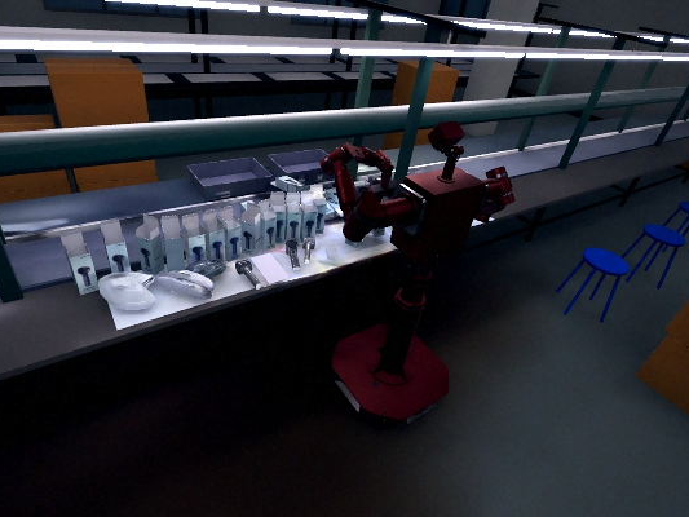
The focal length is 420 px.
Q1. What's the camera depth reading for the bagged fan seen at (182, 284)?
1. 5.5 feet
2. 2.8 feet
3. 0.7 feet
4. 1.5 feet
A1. 1.

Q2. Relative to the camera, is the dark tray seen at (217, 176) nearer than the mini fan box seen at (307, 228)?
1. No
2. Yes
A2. 1.

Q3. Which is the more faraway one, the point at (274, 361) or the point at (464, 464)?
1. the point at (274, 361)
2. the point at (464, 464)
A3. 1.

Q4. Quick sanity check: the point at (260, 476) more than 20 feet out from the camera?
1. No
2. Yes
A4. 1.

